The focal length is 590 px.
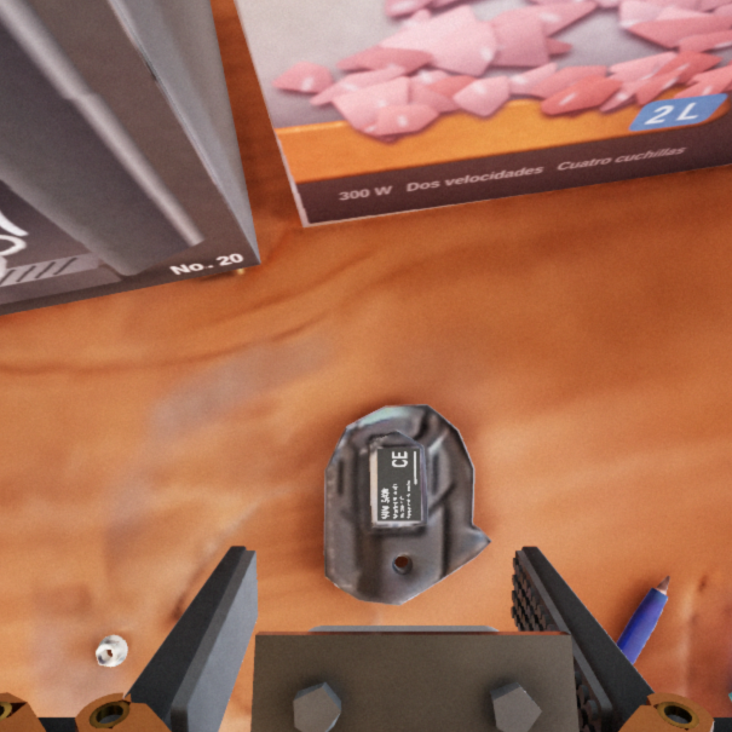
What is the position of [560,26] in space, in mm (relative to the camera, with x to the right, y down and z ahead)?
(58, -101, 176)

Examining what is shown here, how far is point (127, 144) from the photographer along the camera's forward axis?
0.169 metres

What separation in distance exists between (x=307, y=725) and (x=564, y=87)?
0.215 meters

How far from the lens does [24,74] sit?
0.137 m

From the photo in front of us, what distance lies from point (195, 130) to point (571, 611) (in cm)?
16.7

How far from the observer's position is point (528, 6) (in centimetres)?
16.7

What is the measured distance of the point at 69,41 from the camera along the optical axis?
13.0 cm

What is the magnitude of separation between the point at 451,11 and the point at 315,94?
5.0 cm

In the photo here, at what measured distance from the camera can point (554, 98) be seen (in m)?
0.211

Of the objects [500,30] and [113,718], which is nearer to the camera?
[113,718]

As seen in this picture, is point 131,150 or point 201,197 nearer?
point 131,150

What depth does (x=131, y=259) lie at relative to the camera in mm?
244

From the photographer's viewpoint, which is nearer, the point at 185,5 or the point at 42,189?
the point at 42,189

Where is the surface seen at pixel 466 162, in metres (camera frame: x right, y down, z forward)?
(0.042, -0.085, 0.246)

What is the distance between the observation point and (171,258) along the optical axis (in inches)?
9.90

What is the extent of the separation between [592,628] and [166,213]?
7.29 inches

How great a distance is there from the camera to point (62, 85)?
14.2 centimetres
